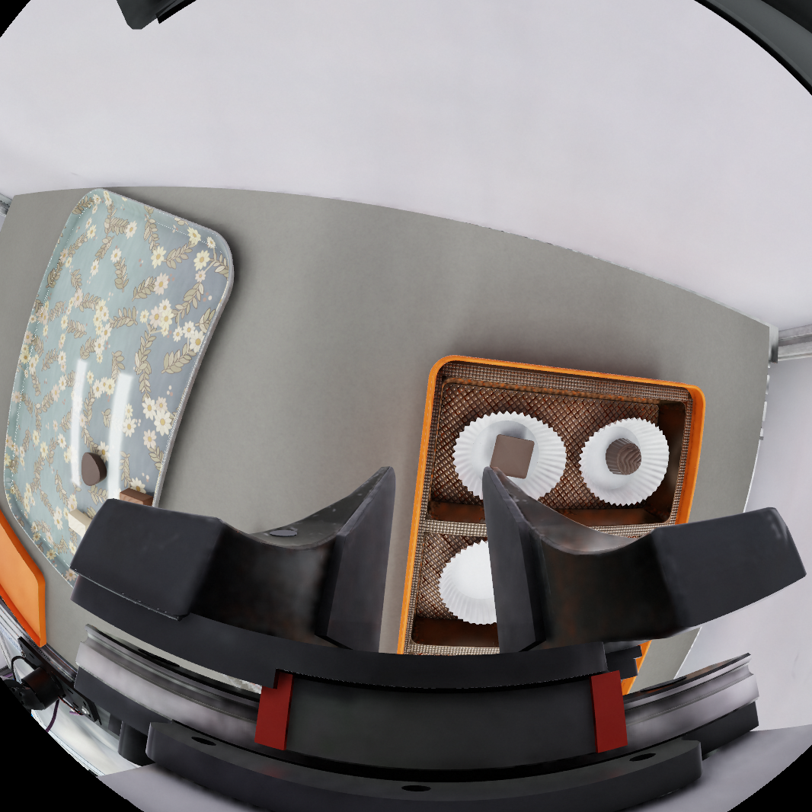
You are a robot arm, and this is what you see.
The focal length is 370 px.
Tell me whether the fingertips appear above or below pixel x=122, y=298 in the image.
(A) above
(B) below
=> B
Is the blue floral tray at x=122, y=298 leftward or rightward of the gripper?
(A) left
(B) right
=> A
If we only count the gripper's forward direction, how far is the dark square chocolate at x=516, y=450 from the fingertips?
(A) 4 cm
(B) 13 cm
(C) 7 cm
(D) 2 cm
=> C
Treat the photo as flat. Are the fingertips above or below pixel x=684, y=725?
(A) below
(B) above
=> B
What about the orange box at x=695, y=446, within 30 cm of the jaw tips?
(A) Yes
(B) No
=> A
